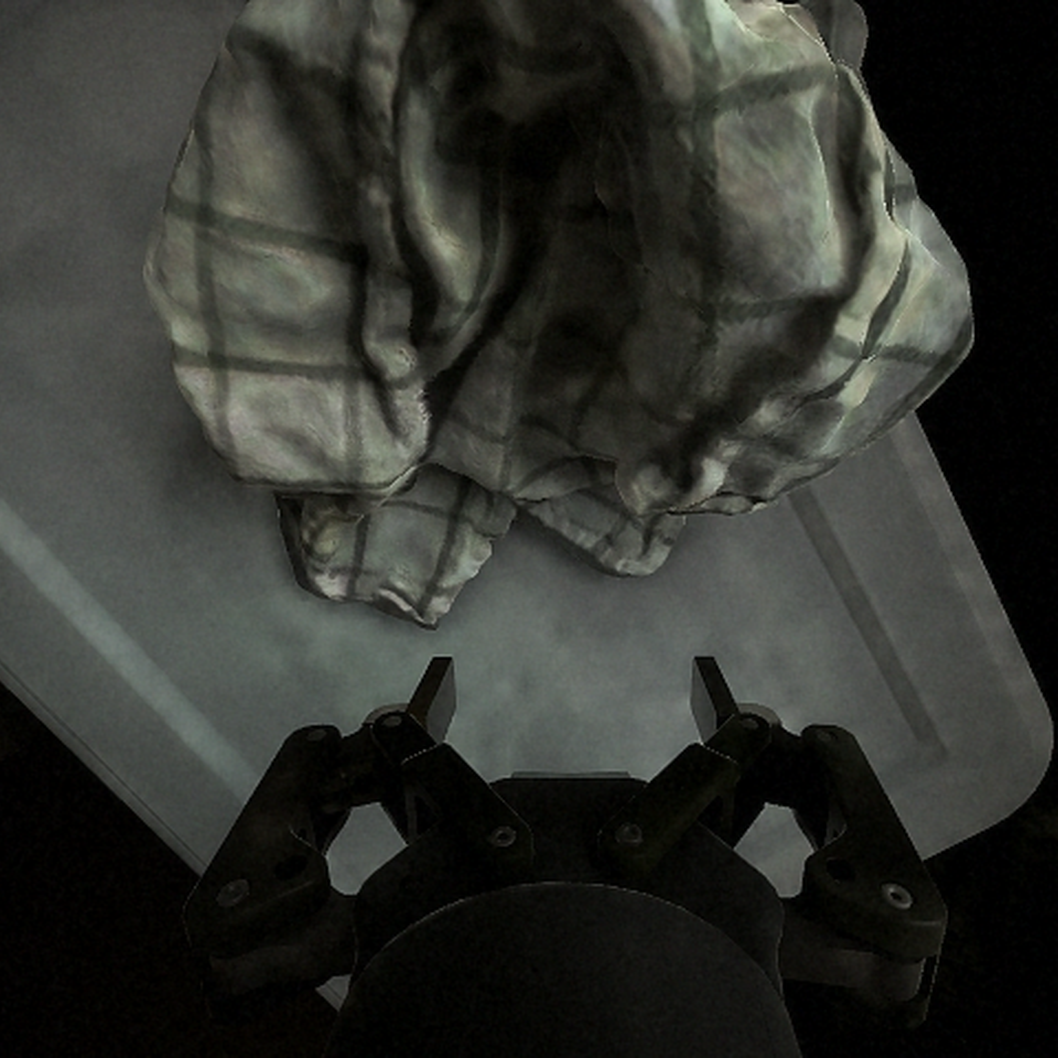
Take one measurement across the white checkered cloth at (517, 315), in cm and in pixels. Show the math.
True size ≈ 21.0 cm
Edge pixels: (156, 315), (971, 315)
Size in pixels = 971 - 156 = 815 px
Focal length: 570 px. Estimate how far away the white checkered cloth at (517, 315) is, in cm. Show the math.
Distance = focal length * true size / size in pixels = 570 * 21.0 / 815 = 14.7 cm
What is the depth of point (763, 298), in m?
0.117
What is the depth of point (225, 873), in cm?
11.2
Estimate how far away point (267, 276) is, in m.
0.152
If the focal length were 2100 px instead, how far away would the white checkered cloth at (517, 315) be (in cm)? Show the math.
Distance = focal length * true size / size in pixels = 2100 * 21.0 / 815 = 54.1 cm
